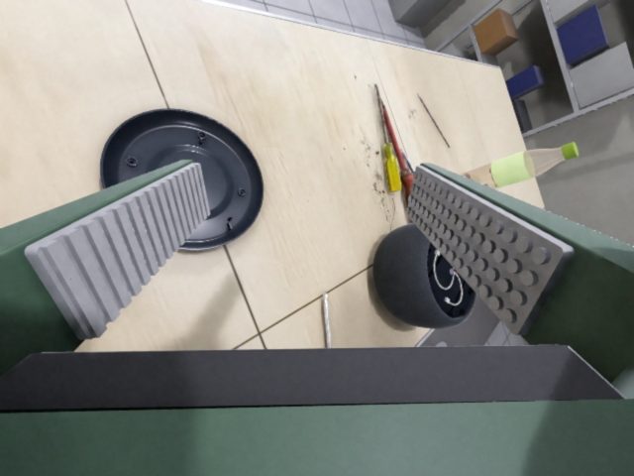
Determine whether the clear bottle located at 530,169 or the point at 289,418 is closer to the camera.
the point at 289,418
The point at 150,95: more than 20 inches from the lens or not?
no
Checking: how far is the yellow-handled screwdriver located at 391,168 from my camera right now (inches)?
17.5 inches
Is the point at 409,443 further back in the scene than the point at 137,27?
no
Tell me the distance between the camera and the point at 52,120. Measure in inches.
8.5 inches
